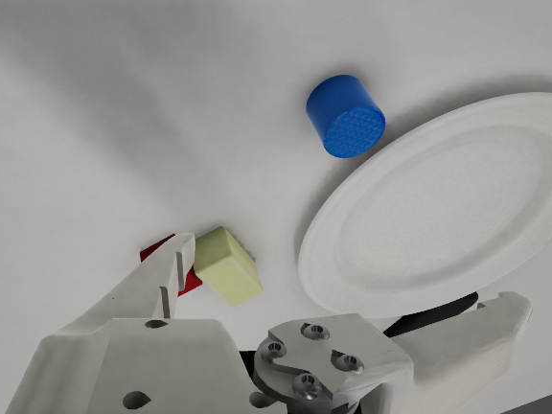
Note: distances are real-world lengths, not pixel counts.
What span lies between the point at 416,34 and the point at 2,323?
0.236 metres

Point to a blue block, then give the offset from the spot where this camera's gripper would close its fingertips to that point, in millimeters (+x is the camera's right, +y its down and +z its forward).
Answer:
(348, 137), offset (41, -39, 33)

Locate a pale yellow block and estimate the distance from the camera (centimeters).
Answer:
(226, 277), 26.3 centimeters

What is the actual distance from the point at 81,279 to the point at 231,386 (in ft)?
0.631

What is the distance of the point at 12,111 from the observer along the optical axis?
18.8 centimetres

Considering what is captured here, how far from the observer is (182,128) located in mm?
216

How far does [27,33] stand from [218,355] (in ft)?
0.419

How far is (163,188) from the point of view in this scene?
236 millimetres

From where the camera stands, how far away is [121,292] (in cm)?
14.0

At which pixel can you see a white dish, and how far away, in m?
(409, 237), 0.318 m

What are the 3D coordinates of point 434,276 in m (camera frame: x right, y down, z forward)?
(0.101, 0.044, 0.357)

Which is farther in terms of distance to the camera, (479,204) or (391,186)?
(479,204)

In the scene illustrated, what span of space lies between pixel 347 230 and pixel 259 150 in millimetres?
84

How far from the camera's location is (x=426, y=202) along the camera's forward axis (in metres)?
0.298

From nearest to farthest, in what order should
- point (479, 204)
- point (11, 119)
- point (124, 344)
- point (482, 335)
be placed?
point (124, 344)
point (482, 335)
point (11, 119)
point (479, 204)

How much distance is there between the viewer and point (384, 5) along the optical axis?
20.2cm

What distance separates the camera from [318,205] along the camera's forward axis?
0.905 feet

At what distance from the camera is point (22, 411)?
0.315 ft

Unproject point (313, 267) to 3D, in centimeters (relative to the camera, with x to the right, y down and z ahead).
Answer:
(2.0, 3.2, 29.3)

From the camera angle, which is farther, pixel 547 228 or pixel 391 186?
pixel 547 228
